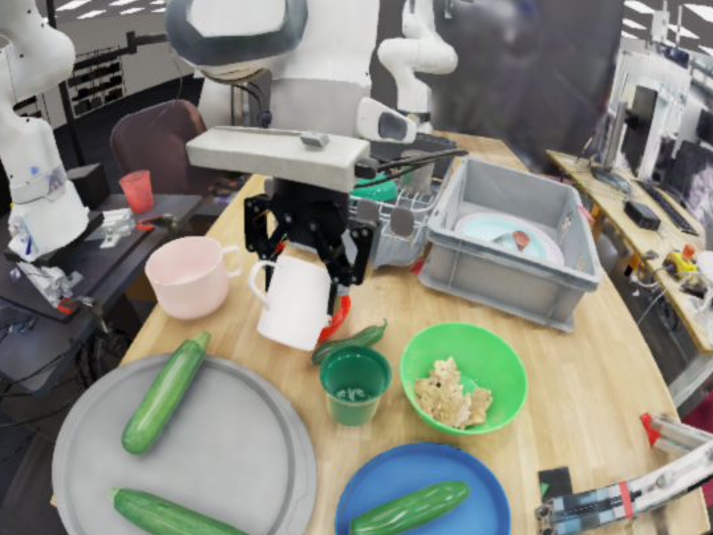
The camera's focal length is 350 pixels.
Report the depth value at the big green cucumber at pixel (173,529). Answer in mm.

225

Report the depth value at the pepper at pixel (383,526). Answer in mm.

256

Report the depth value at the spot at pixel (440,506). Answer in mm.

270

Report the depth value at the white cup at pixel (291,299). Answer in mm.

325

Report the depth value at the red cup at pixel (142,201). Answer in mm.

694

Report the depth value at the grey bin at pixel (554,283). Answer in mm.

478

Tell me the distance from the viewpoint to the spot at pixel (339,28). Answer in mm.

219

